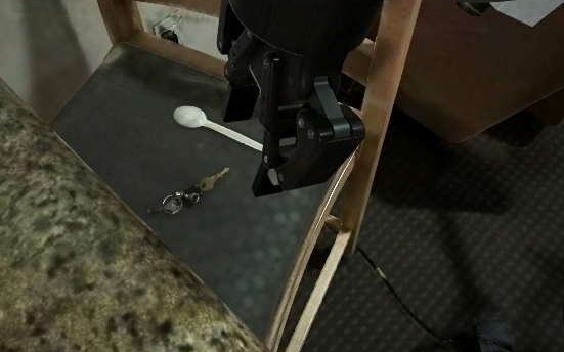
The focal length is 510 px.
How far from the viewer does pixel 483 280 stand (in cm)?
123.2

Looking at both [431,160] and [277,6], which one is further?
[431,160]

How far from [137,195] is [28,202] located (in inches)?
15.20

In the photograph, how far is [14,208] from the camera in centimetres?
26.8

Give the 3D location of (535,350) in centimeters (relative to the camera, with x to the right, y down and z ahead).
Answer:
(56.1, 38.6, 115.0)

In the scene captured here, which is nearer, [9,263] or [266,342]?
[9,263]

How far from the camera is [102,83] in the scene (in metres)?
0.74

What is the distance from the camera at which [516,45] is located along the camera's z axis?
101.4cm

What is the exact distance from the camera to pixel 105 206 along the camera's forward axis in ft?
0.89

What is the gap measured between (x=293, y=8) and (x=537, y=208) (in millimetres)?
1296

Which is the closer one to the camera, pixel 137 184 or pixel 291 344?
pixel 137 184

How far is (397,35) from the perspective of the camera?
0.57 meters

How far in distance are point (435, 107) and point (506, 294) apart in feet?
1.62

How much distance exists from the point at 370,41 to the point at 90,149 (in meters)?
0.39

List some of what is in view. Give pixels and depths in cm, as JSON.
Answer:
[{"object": "white plastic spoon", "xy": [187, 113], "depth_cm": 69.8}]

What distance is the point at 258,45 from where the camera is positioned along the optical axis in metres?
0.28

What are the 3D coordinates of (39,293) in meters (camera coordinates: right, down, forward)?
(-0.115, 0.056, 0.245)

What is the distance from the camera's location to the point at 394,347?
1156 mm
